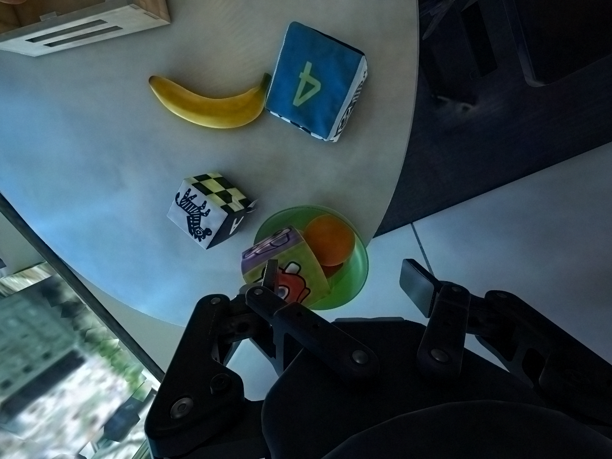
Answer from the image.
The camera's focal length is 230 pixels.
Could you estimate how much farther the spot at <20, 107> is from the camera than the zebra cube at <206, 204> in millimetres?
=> 124 mm
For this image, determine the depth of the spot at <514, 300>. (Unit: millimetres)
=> 109 mm
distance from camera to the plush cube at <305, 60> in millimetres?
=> 213 mm
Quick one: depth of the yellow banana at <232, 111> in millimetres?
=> 296 mm
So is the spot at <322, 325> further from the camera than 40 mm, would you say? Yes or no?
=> yes
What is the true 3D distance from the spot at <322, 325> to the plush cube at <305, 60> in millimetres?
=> 230 mm
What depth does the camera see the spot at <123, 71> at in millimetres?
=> 354 mm
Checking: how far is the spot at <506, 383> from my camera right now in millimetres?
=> 71 mm
